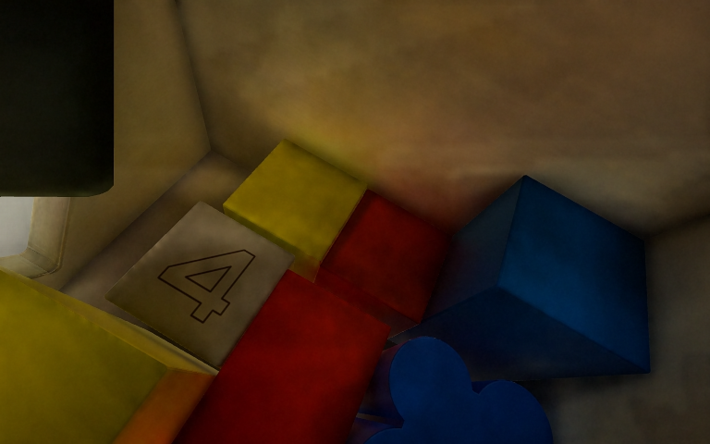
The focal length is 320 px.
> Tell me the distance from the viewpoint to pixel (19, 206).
Approximately 11.1 cm
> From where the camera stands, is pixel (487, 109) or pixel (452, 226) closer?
Pixel (487, 109)
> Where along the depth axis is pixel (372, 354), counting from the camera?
Approximately 7.2 cm
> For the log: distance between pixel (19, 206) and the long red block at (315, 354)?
Approximately 12.1 cm
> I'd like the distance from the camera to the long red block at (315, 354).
Approximately 6.9 cm
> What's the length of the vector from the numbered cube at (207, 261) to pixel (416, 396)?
Approximately 5.4 cm
